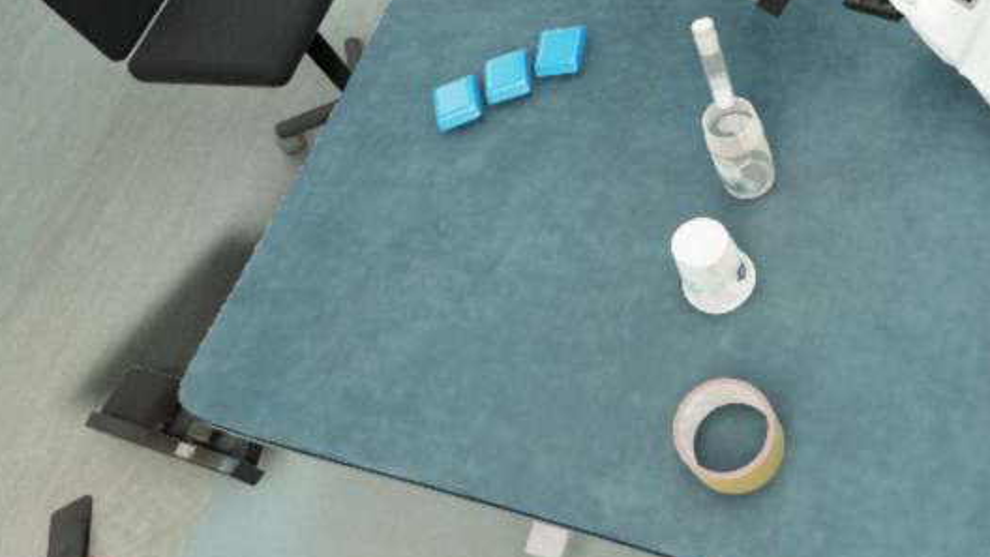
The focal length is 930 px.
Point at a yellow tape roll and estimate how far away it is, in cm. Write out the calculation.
Location: (719, 387)
Endpoints: (696, 388), (761, 485)
Span in pixels = sqrt((761 - 696)^2 + (485 - 388)^2) = 117 px
Actual span ≈ 10.0 cm
Distance = focal length * actual span / span in pixels = 930 * 10.0 / 117 = 79.5 cm
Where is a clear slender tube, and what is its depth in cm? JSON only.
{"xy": [713, 75], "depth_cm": 88.2}
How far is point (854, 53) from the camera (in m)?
1.045
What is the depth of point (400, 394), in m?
1.001
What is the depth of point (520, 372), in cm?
96.7
